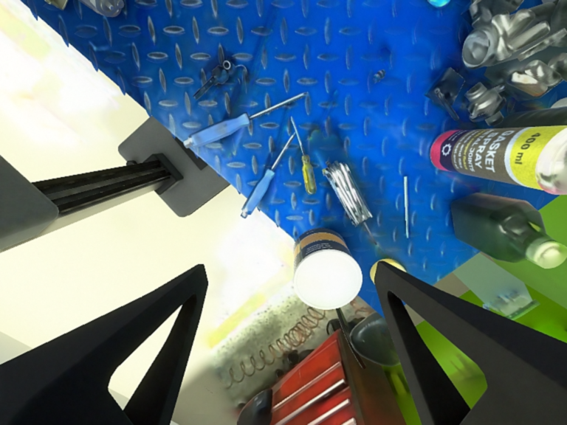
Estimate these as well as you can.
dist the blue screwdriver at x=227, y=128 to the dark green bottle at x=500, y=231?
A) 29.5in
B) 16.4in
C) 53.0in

B)

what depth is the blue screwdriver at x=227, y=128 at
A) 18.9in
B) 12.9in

B)

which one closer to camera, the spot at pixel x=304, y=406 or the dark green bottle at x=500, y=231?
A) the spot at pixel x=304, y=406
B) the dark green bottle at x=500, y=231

B)

